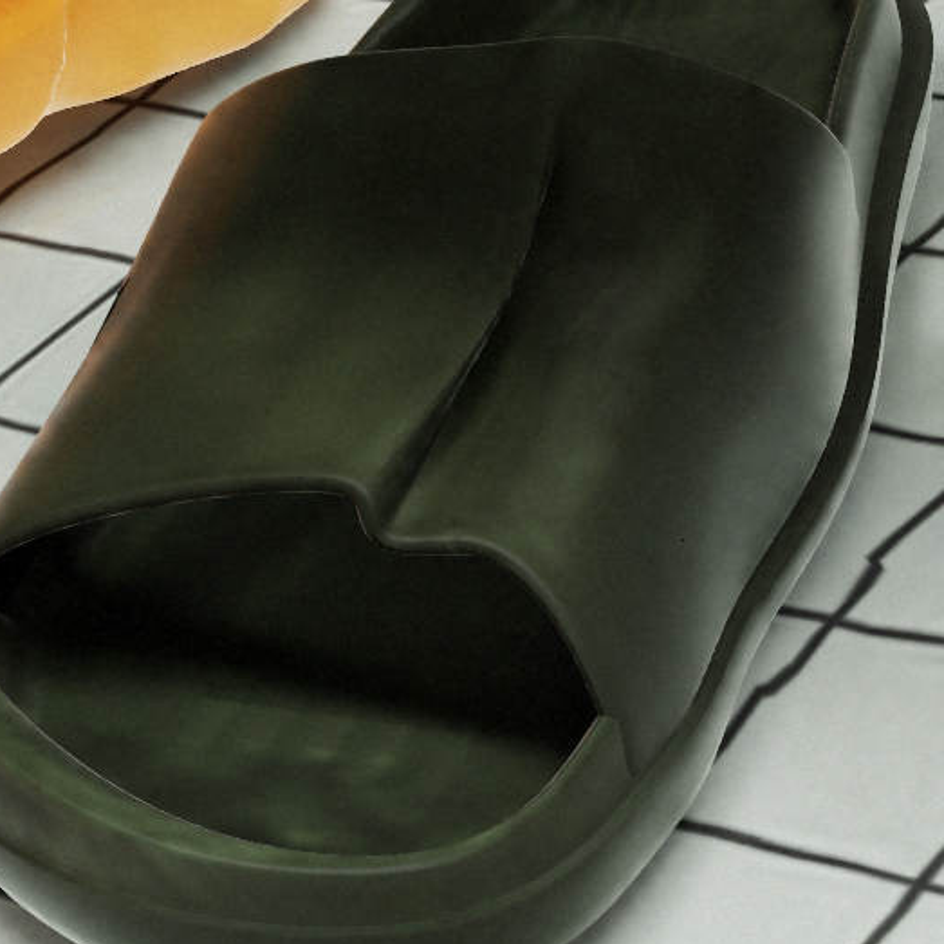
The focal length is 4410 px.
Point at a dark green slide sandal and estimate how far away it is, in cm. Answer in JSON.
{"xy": [580, 430], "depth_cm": 55.2}
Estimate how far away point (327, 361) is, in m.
0.561
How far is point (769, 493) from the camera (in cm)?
58.4
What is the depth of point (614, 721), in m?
0.537
